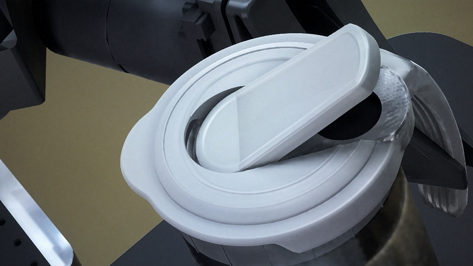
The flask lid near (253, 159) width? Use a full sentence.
To grasp the flask lid near (253, 159), the gripper must open about 8.6 cm.

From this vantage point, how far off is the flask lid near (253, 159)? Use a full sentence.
The z-distance from the camera to the flask lid near (253, 159) is 31.3 cm.

